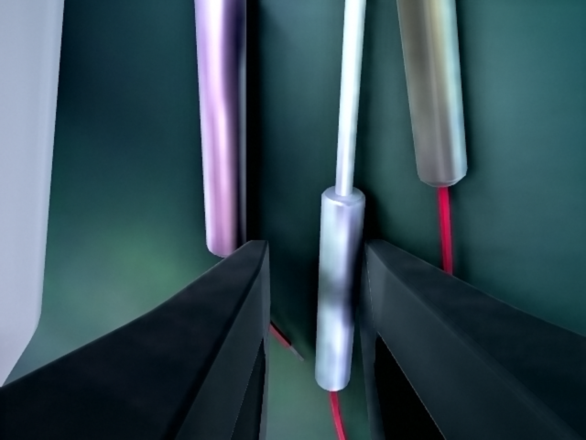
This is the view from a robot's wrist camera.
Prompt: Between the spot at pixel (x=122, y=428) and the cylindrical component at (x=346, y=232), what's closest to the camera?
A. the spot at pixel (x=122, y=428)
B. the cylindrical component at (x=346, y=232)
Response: A

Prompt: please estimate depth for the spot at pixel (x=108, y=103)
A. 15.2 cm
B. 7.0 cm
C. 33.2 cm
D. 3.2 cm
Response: B

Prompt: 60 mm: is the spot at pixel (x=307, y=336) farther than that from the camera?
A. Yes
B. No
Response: A

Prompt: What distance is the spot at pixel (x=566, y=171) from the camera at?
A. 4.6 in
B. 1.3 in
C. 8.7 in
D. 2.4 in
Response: D

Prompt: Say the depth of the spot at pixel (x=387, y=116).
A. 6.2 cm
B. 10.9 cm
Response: A

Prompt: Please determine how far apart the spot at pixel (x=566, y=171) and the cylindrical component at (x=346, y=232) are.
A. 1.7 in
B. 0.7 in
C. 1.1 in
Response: C

